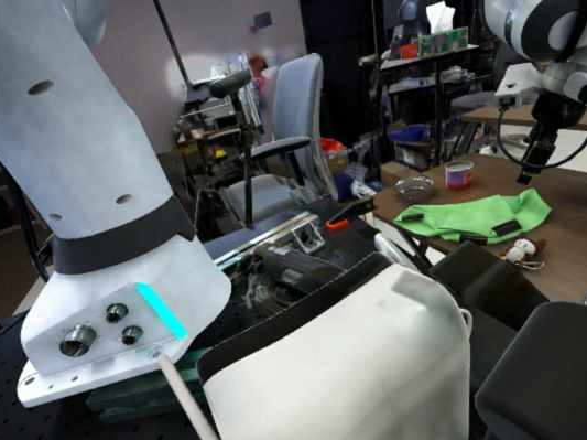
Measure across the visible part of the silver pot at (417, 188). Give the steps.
True size ~ 9.2 cm
Edge pixels: (396, 192), (431, 186)
Apparent size = sqrt((431 - 396)**2 + (192 - 186)**2) = 36 px
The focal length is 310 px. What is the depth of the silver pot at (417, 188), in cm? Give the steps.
Distance = focal length * true size / apparent size = 310 * 9.2 / 36 = 79.2 cm
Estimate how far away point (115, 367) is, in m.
0.31
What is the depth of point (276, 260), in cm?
44.5
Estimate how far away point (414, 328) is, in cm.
19.0
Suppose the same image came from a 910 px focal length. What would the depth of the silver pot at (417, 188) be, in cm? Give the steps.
Distance = focal length * true size / apparent size = 910 * 9.2 / 36 = 232.6 cm
